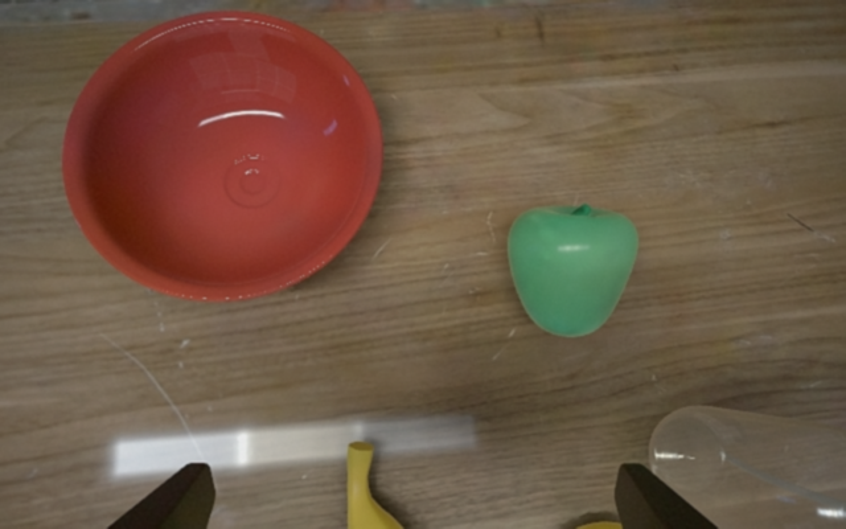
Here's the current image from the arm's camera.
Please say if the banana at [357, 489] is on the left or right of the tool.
Left.
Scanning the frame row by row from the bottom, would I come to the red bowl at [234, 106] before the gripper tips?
No.
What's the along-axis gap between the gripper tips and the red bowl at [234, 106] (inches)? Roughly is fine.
Roughly 9 in.
